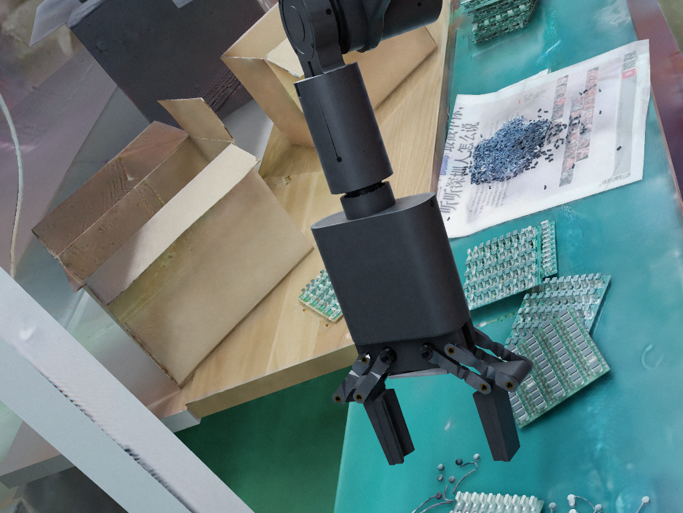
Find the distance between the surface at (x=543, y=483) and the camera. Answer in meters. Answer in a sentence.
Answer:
It's 0.762 m away.
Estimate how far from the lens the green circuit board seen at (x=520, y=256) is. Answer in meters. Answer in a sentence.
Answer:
That's 0.949 m.
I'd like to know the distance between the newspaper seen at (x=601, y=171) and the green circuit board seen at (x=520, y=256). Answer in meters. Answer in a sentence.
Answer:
I'd say 0.144 m.
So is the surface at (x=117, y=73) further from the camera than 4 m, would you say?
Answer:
No.
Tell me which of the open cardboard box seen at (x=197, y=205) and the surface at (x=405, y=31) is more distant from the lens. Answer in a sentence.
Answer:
The open cardboard box seen at (x=197, y=205) is deeper.
